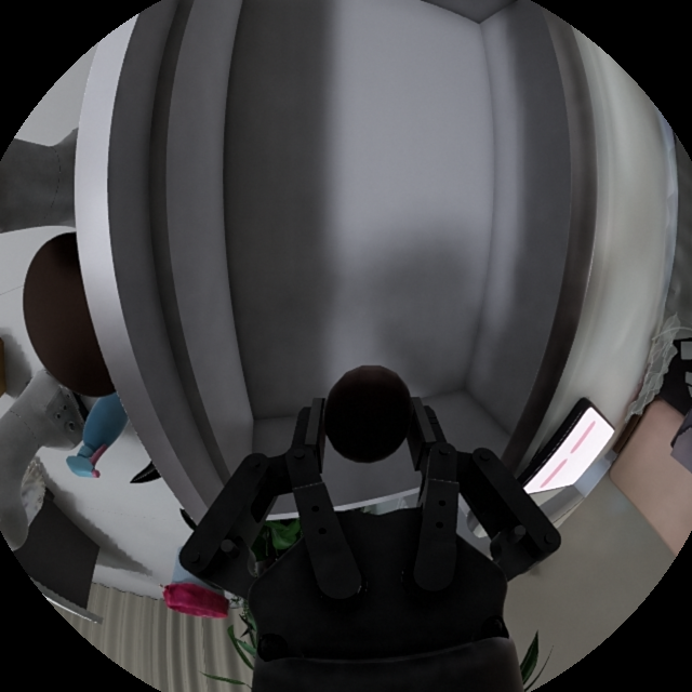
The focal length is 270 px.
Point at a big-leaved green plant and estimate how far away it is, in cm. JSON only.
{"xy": [250, 628], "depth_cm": 31.6}
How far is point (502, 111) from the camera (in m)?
0.181
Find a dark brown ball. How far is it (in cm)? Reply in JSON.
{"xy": [357, 416], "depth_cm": 11.8}
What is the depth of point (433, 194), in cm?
23.0
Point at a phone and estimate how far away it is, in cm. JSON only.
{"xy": [557, 469], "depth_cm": 13.8}
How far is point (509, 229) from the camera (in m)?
0.232
